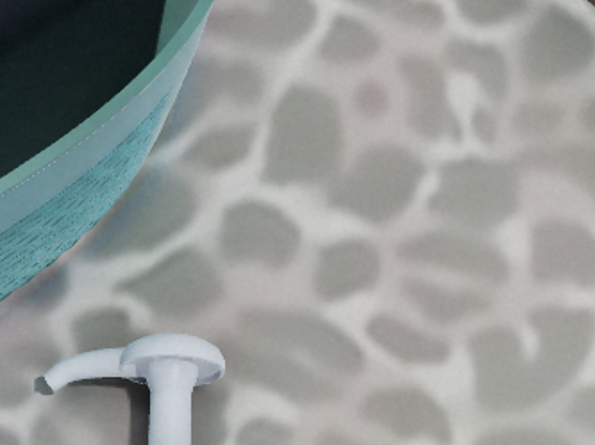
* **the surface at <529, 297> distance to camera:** 61.0 centimetres
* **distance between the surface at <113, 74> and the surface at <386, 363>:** 9.7 centimetres
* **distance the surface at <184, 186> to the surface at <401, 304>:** 6.0 centimetres
